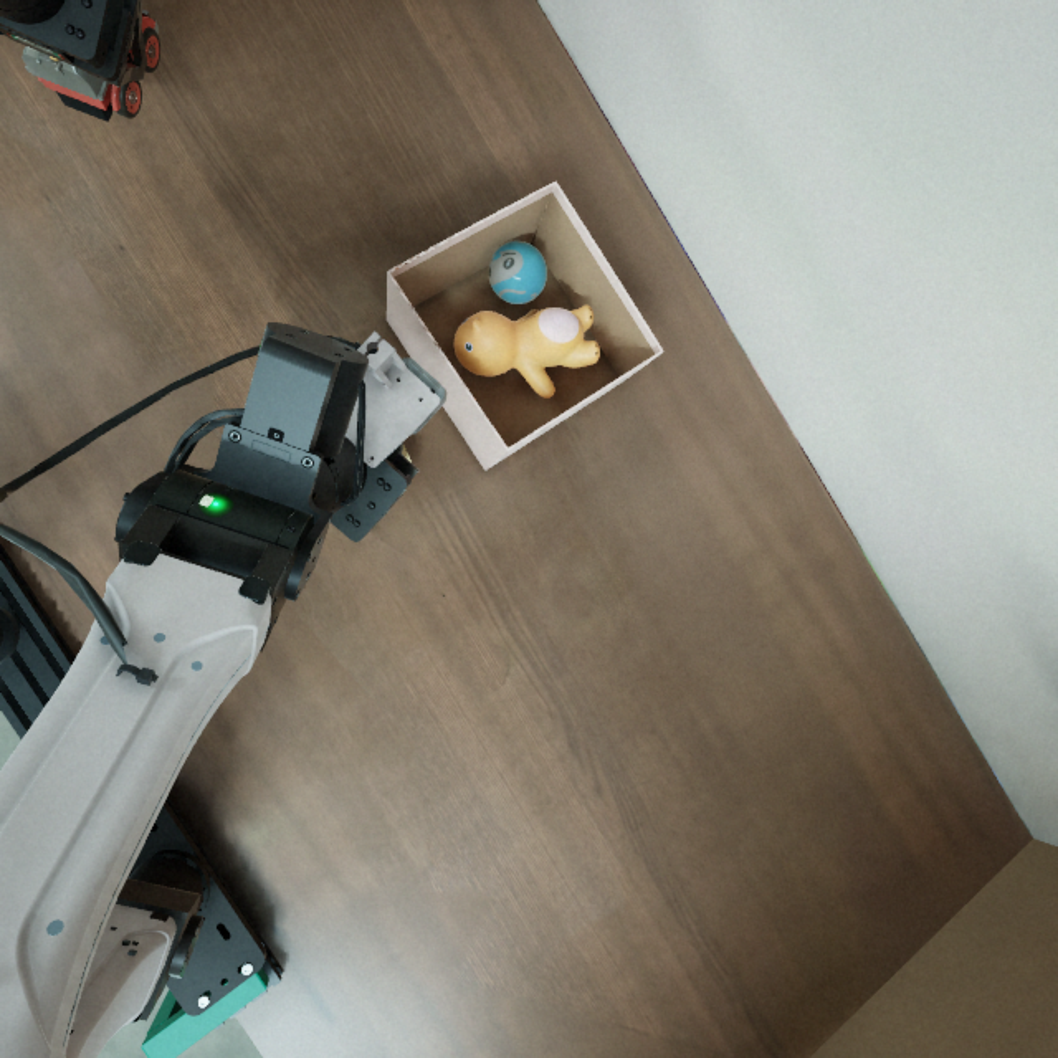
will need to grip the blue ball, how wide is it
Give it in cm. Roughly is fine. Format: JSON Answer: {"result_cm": 6}
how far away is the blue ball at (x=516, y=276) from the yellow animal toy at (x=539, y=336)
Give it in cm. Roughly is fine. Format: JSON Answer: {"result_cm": 7}
